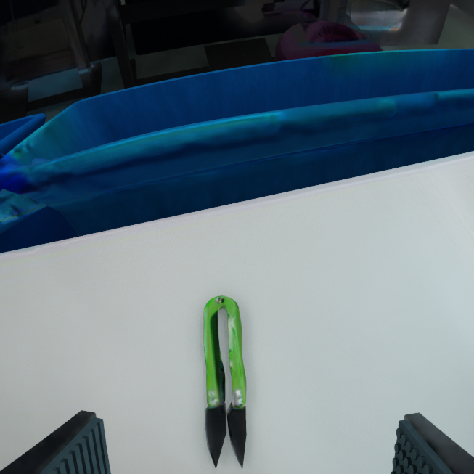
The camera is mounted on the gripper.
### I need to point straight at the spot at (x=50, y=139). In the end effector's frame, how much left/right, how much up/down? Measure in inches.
10 in to the left, 7 in up

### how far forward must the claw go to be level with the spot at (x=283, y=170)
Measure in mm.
297 mm

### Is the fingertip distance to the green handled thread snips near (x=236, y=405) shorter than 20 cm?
yep

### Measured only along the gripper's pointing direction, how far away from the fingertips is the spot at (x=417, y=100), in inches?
9 in

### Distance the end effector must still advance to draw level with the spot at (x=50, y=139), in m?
0.31 m

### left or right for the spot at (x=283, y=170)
right

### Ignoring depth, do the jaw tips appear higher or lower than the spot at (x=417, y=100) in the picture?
lower

